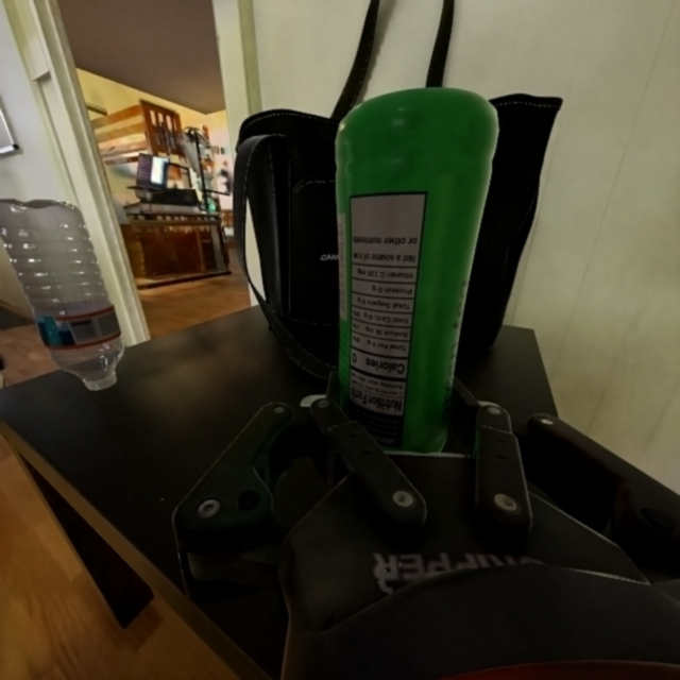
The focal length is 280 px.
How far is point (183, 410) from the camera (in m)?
0.278
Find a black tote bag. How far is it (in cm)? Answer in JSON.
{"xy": [294, 240], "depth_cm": 39.7}
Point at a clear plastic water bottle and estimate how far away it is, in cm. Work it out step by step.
Location: (87, 341)
Endpoints: (32, 199), (101, 389)
Size in pixels = √((101 − 32)² + (389 − 199)²) = 202 px
Physical size ≈ 19.0 cm
Depth = focal length × physical size ÷ size in pixels = 280 × 19.0 ÷ 202 = 26.3 cm
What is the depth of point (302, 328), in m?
0.437
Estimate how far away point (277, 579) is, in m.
0.066
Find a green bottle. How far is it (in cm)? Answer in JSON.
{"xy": [407, 278], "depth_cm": 10.5}
